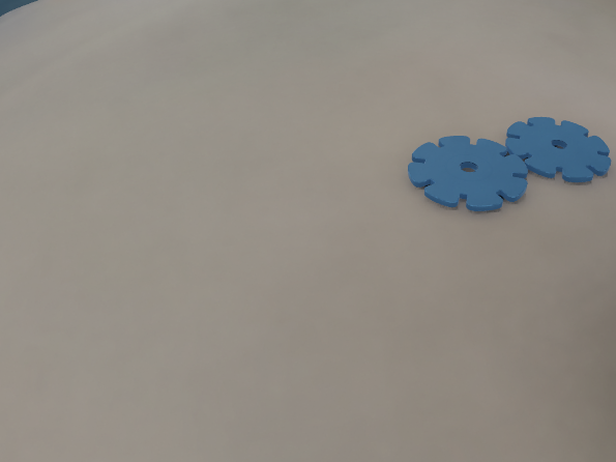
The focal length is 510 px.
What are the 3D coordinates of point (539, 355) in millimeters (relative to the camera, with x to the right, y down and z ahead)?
(45, 23, 89)

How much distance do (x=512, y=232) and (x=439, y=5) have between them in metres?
0.181

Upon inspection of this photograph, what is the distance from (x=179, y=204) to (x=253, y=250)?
3.1 cm

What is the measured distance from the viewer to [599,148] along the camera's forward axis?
0.134 meters

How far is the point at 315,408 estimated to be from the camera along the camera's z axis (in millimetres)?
87

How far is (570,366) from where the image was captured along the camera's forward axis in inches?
3.40

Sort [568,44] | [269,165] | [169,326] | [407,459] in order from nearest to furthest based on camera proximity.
[407,459] → [169,326] → [269,165] → [568,44]

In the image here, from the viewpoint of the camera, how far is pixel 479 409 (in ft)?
0.271

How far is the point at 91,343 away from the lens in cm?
10.3

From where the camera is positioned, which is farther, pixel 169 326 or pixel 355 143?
pixel 355 143

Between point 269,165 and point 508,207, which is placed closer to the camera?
point 508,207

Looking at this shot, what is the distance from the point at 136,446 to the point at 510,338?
2.93 inches

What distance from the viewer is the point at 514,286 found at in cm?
10.3

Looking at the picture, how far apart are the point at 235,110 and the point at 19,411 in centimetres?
12.3

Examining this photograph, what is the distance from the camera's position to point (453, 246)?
11.4cm

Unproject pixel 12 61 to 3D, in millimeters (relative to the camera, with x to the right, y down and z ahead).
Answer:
(-194, -116, 287)

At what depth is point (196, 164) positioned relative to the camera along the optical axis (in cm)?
15.2
